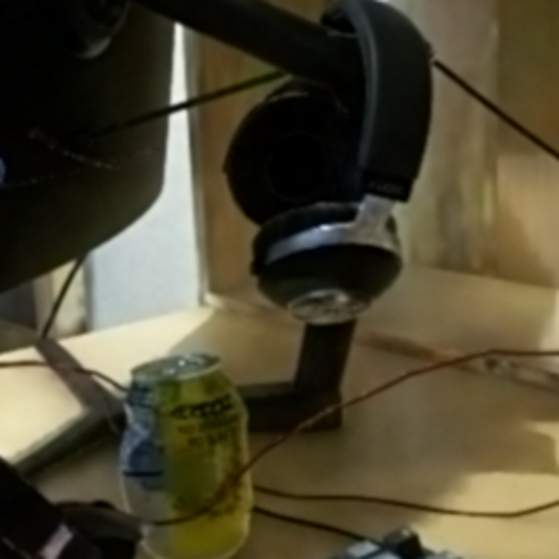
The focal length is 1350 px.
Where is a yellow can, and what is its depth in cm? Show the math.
Position in the image: (193, 405)
Edges: (125, 437), (245, 437)
Apparent size = 245 - 125 = 120 px
Physical size ~ 6.9 cm
Distance from the camera = focal length * physical size / apparent size = 1350 * 6.9 / 120 = 77.6 cm
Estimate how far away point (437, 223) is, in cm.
151.7
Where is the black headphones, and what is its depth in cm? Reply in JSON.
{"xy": [267, 155], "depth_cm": 100.2}
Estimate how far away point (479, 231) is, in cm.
147.0
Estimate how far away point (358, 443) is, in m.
0.983
